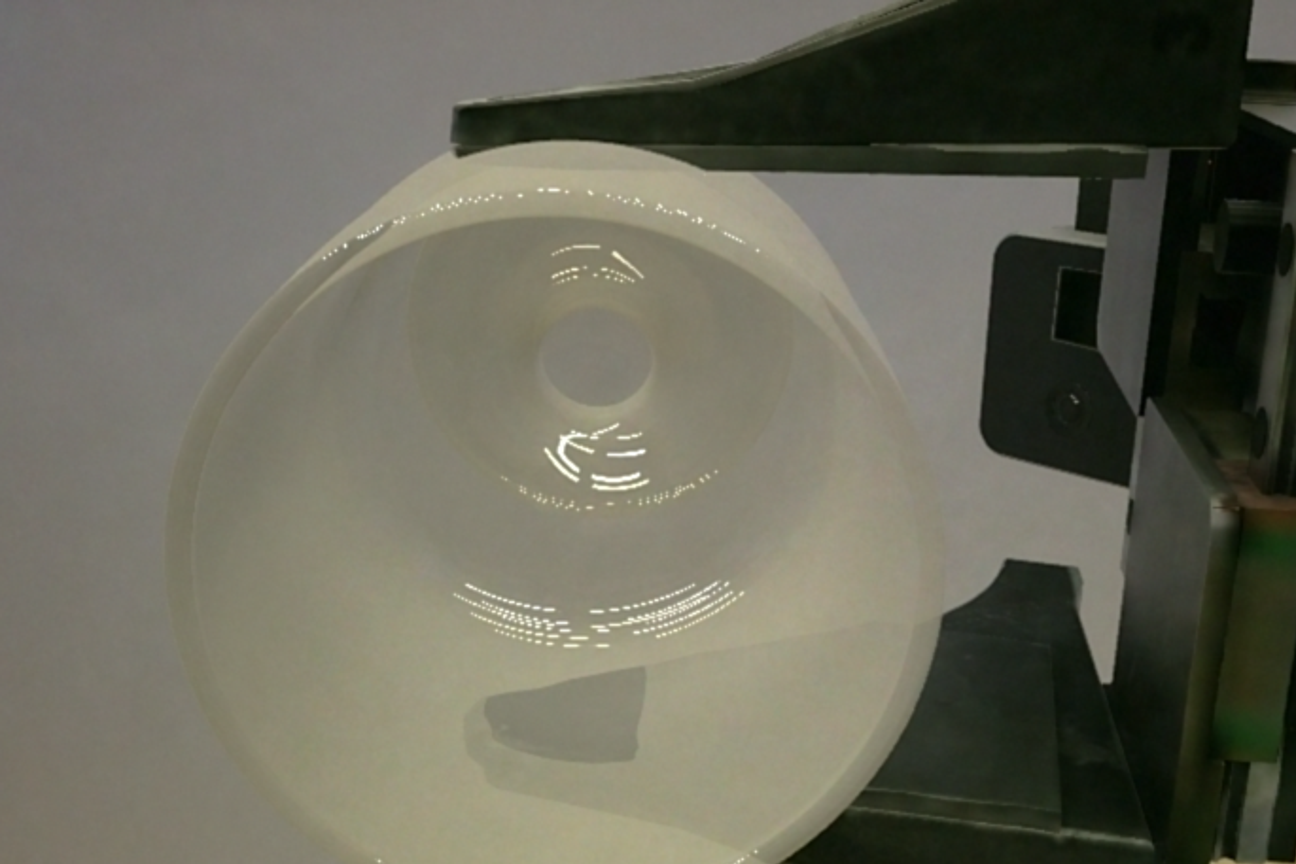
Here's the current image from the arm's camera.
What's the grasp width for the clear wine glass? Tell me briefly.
The clear wine glass: about 2.7 inches.
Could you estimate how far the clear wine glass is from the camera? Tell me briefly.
Somewhere near 9.0 inches.
